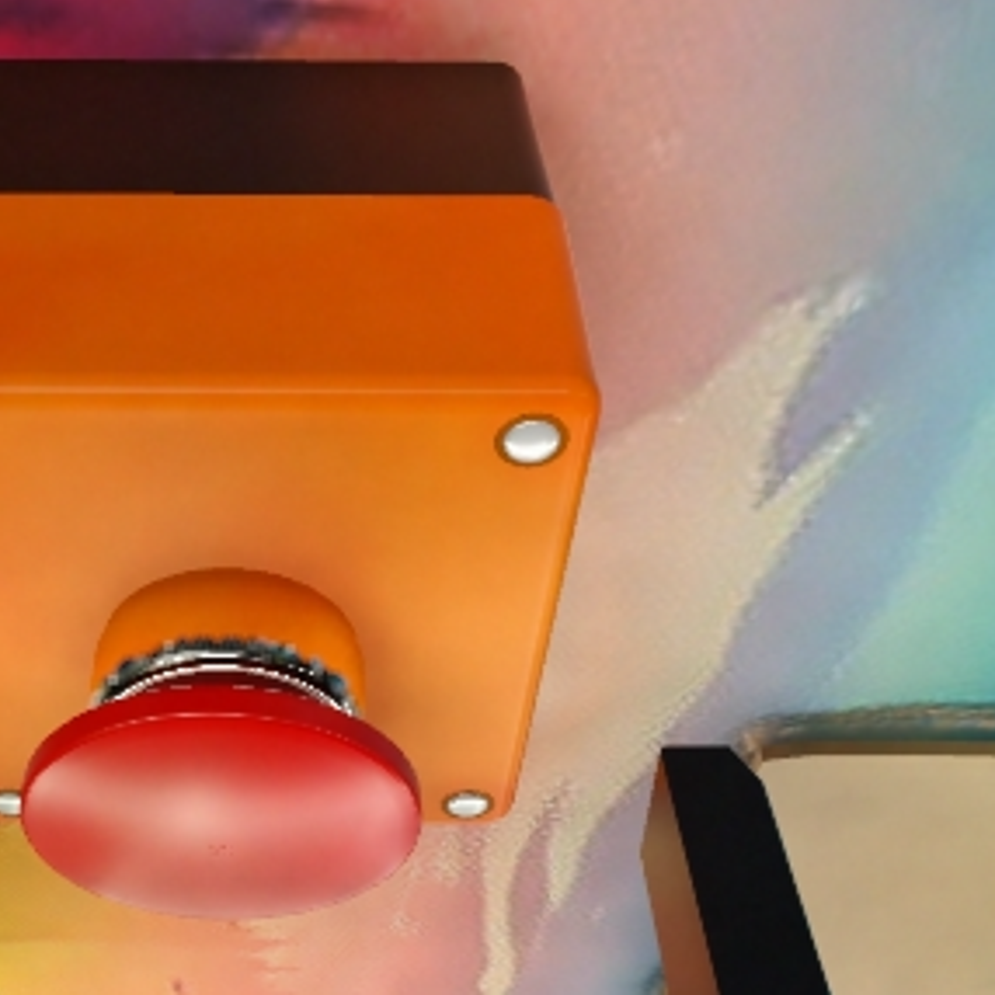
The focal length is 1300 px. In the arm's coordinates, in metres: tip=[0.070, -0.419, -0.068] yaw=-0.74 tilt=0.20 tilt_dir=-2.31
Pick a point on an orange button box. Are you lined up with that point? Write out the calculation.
Orange button box: at (273, 586)
Going straight down, the gripper lands at: (235, 706)
Offset right in the image ≈ 0.005 m
Offset up in the image ≈ 0.014 m
Image right, in the arm's axes = (cos(yaw), sin(yaw)) = (cos(-0.74), sin(-0.74)) = (0.738, -0.674)
Image up, in the arm's axes = (-sin(yaw), cos(yaw)) = (0.674, 0.738)
Move = offset right · image right + offset up · image up = 0.005 · (0.738, -0.674) + 0.014 · (0.674, 0.738) = (0.013, 0.007) m
New position = tip + move = (0.070, -0.419) + (0.013, 0.007) = (0.083, -0.412) m
Length of the move = √(0.013² + 0.007²) = 0.015 m
Lined up (within 0.02 m)? 0.015 < 0.02, so yes
